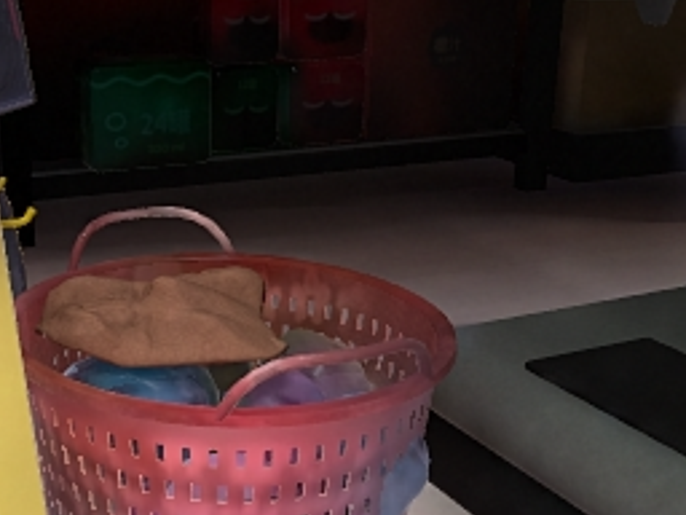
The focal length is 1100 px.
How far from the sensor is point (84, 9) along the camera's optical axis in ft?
6.66

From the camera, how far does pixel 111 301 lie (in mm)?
765

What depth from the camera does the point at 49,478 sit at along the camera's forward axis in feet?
2.54

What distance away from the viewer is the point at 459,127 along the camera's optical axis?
2435mm

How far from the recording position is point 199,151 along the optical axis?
206.2cm

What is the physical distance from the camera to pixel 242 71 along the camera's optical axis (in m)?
2.14

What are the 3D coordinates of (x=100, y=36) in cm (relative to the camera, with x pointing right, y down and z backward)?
(-46.3, -42.2, -205.8)

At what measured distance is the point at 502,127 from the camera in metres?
2.49

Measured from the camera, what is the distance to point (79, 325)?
739 millimetres

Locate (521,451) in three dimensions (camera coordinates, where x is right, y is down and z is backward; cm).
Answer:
(15.2, 17.0, -99.1)

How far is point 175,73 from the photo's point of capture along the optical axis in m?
2.00
